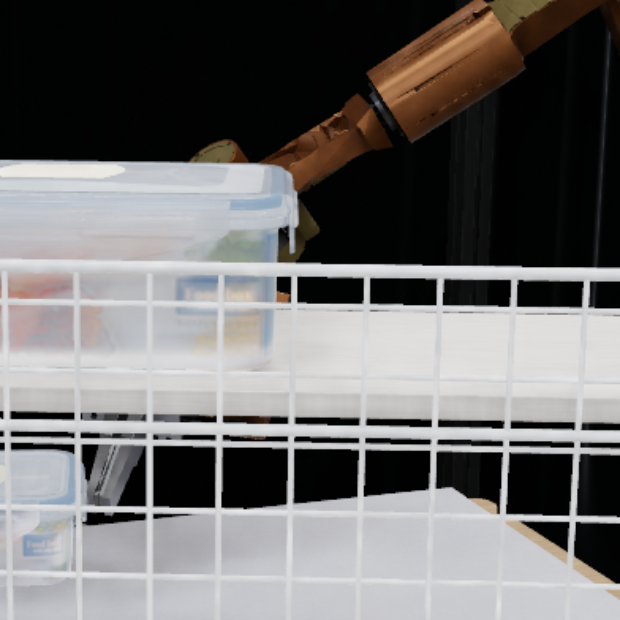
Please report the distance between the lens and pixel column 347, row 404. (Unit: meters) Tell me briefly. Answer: Roughly 0.52 m.
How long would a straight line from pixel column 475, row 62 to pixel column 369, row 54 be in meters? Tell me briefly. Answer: Best guess: 1.08 m.
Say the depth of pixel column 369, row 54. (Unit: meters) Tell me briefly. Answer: Somewhere near 2.02 m.
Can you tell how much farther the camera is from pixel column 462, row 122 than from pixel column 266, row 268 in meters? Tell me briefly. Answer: Around 1.50 m deeper.
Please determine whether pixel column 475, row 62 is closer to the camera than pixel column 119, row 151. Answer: yes
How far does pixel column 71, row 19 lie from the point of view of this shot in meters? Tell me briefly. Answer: Depth: 1.86 m.
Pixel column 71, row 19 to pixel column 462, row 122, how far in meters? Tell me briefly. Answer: Somewhere around 0.56 m.
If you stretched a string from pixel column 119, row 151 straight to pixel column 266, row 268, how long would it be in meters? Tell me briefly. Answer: ~1.48 m
